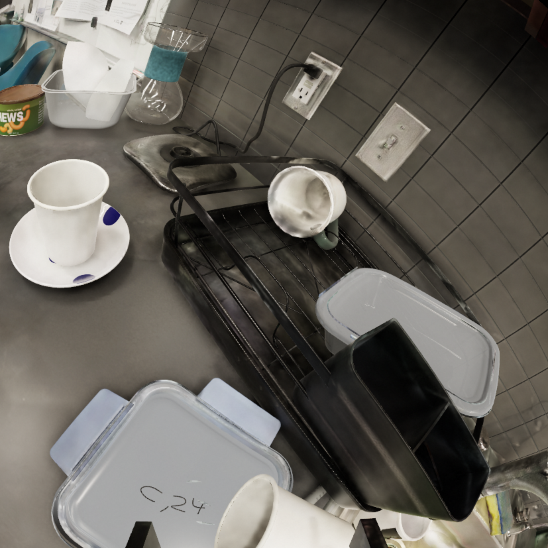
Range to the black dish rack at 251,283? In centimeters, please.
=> About 20.7 cm.
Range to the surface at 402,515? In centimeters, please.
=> About 36.1 cm.
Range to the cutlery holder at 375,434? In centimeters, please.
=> About 16.4 cm.
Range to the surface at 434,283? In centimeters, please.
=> About 40.5 cm.
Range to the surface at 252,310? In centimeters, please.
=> About 33.5 cm.
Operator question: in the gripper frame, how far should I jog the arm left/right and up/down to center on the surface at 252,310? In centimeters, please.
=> It's 0.1 cm to the right and 4.0 cm up.
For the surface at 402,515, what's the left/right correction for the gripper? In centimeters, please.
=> Maybe 25.0 cm to the right.
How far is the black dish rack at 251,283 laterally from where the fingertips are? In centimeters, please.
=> 0.1 cm to the left, roughly.
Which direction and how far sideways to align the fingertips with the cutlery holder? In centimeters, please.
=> That's 7.7 cm to the right.
